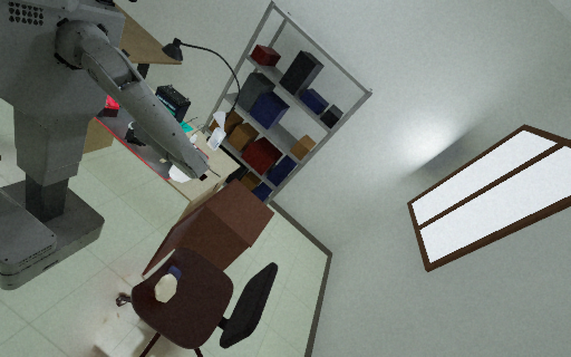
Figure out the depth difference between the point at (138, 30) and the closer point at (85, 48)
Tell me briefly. 1.707 m more distance.
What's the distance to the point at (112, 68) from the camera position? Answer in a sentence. I'd estimate 0.741 m.
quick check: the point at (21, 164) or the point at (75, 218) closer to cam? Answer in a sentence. Pretty sure it's the point at (21, 164).
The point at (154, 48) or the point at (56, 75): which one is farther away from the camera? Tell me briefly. Farther: the point at (154, 48)
